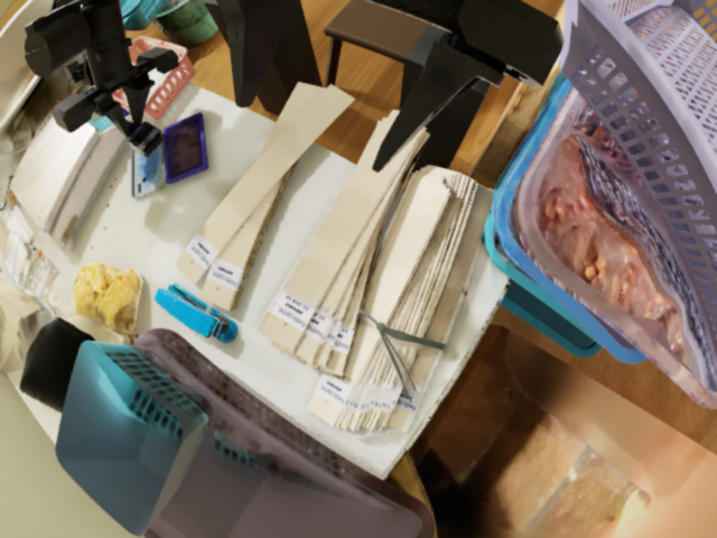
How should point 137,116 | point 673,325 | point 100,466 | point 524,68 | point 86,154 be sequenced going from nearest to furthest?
1. point 524,68
2. point 673,325
3. point 100,466
4. point 137,116
5. point 86,154

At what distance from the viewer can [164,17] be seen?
32.65 inches

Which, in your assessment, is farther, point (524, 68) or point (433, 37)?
point (433, 37)

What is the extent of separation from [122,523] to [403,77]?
75.2cm

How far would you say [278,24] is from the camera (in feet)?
0.523

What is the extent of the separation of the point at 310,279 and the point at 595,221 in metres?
0.308

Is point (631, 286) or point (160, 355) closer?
point (631, 286)

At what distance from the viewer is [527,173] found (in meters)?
0.240

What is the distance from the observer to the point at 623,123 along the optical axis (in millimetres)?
186

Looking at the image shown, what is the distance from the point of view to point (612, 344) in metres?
0.320

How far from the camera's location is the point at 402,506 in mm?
312

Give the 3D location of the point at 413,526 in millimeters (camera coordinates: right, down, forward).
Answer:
(65, 300, 318)

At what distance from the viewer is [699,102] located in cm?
17.3

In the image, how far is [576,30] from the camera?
0.480 ft

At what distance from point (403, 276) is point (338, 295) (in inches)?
3.19

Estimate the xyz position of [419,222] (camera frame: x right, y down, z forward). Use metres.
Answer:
(0.076, -0.058, 0.419)

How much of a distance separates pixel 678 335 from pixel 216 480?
494 mm
